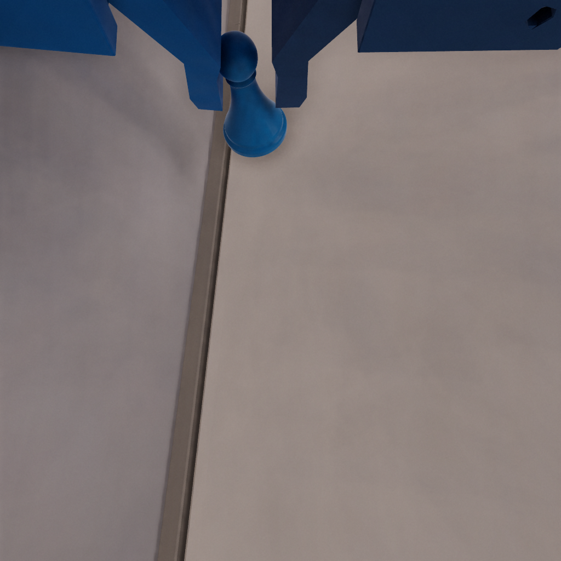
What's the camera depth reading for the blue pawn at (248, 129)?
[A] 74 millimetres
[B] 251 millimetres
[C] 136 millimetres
A
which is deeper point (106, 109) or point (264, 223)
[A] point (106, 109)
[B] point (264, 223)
B
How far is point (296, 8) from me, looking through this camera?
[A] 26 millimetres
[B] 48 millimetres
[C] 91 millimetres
B
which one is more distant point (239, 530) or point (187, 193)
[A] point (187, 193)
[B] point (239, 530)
A
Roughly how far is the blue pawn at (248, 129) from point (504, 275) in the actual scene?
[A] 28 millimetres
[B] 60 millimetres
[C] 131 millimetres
B
